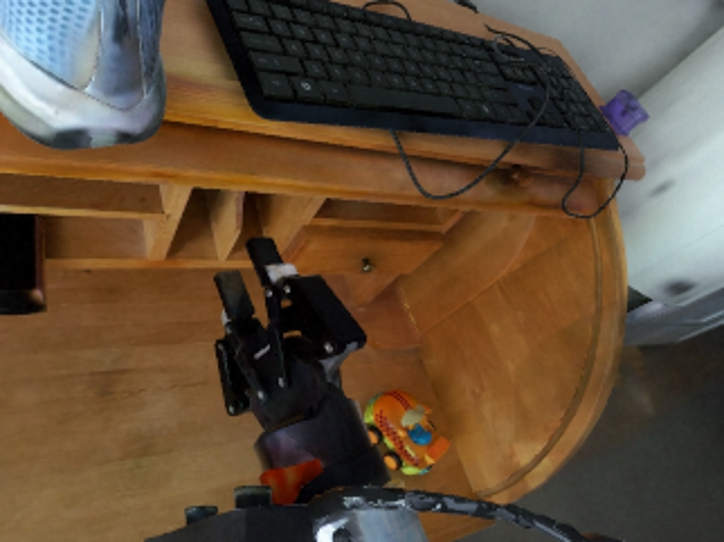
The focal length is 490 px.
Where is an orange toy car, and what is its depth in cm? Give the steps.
Location: (421, 437)
Edges: (380, 393), (429, 469)
Apparent size = √((429 - 380)² + (469 - 393)²) = 90 px
True size ≈ 12.3 cm
Depth = focal length × true size / apparent size = 490 × 12.3 / 90 = 67.0 cm
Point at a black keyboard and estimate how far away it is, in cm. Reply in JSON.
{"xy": [266, 43], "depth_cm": 33.5}
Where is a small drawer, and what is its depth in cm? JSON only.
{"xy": [338, 253], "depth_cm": 58.5}
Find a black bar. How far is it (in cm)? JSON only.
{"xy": [14, 259], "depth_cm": 44.6}
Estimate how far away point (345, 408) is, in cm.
29.8
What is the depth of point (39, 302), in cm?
44.8
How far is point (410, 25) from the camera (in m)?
0.443
